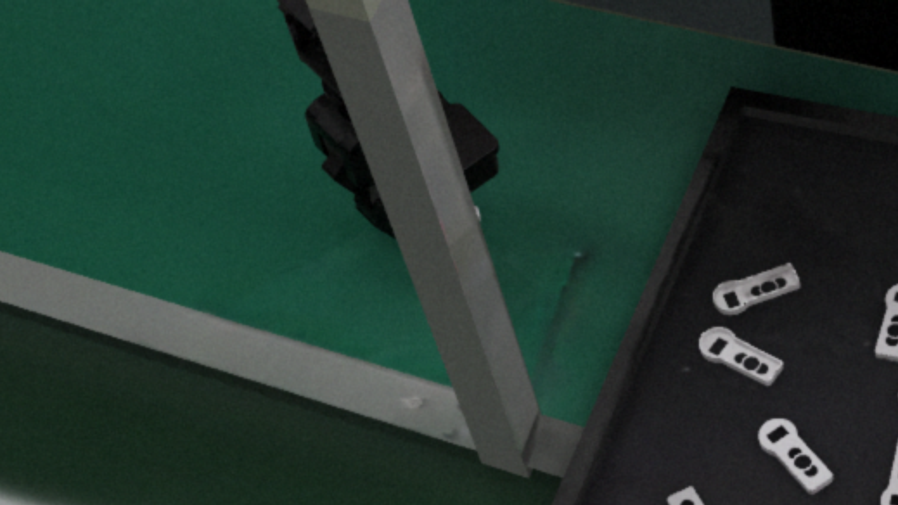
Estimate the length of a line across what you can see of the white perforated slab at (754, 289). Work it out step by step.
Actual size ≈ 5.8 cm
Edge pixels: (714, 303), (797, 276)
Size in pixels = √((797 − 714)² + (303 − 276)²) = 87 px
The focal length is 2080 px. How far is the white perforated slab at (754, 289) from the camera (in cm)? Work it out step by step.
Distance = focal length × actual size ÷ size in pixels = 2080 × 5.8 ÷ 87 = 138.7 cm
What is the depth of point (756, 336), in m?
1.371
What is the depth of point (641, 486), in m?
1.322
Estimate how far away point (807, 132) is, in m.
1.462
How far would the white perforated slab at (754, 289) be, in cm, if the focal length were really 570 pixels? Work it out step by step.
Distance = focal length × actual size ÷ size in pixels = 570 × 5.8 ÷ 87 = 38.0 cm
